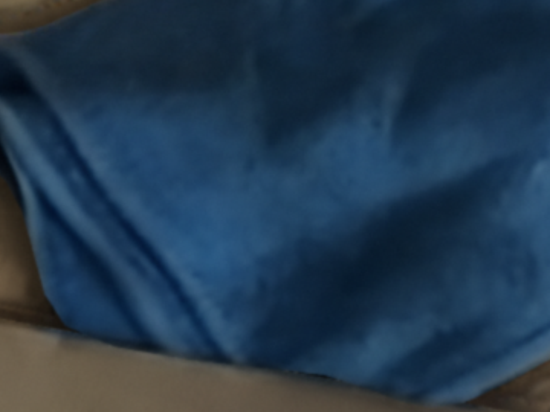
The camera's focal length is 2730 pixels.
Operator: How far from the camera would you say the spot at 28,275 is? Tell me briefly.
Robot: Somewhere near 550 mm.
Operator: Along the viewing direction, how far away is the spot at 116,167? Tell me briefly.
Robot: Maybe 523 mm.
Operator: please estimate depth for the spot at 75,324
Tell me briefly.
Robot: Somewhere near 539 mm.
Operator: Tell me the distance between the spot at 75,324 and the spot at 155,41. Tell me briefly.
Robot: Close to 58 mm.
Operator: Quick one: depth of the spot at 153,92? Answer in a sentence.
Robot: The depth is 525 mm.
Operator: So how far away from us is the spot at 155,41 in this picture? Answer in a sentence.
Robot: The camera is 532 mm from the spot at 155,41.
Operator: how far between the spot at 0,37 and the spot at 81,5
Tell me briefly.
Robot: Somewhere around 23 mm.
